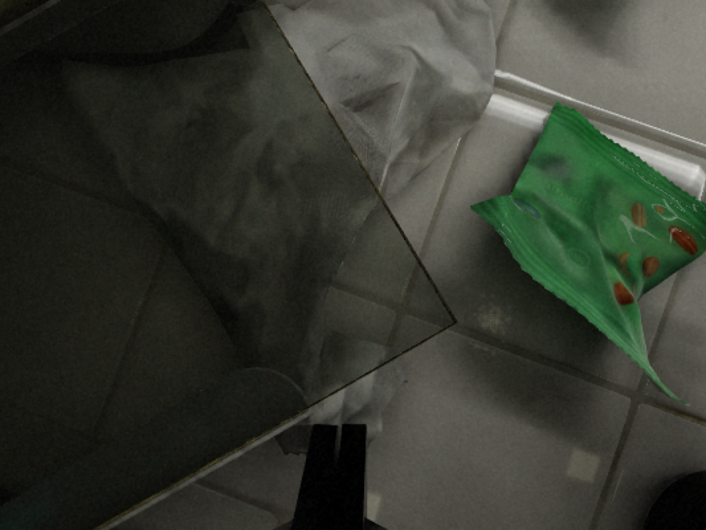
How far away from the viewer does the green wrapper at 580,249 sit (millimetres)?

106 mm

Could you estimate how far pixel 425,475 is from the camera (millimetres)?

136 mm

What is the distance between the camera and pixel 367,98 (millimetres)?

110 mm

